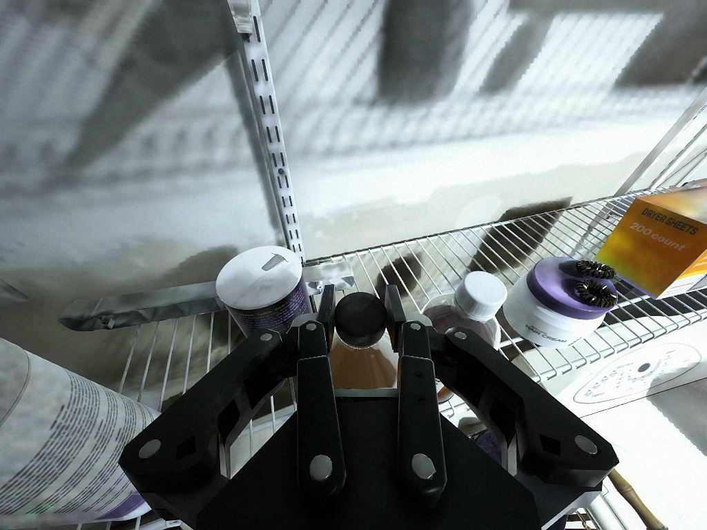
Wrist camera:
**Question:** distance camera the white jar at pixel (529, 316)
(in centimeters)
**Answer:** Approx. 33.1 cm.

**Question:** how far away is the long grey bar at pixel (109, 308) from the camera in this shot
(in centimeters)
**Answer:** Approx. 35.0 cm.

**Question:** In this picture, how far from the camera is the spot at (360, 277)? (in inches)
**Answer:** Approx. 23.0 in.

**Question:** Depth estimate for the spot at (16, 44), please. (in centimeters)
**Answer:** Approx. 21.4 cm.

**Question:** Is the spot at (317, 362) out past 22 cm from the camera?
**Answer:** No.

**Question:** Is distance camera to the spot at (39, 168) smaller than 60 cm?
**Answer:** Yes.

